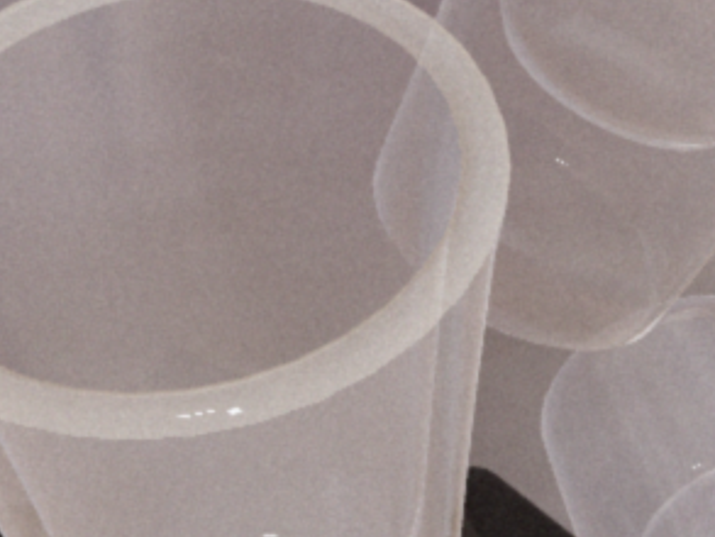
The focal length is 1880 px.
the spot at 516,399 z-depth (metres): 0.178
viewer distance to the spot at 499,460 (metres): 0.183
depth margin the spot at 525,482 over the small clear glass seen at 218,303 (metres): 0.065
the spot at 516,399 distance from the small clear glass seen at 218,303 (metres): 0.062
the spot at 523,389 distance from viewpoint (metres): 0.177
